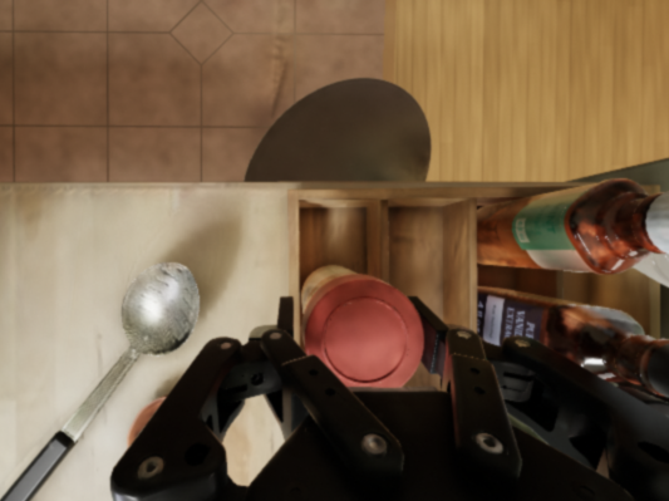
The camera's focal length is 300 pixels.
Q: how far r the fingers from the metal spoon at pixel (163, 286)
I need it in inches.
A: About 6 in.
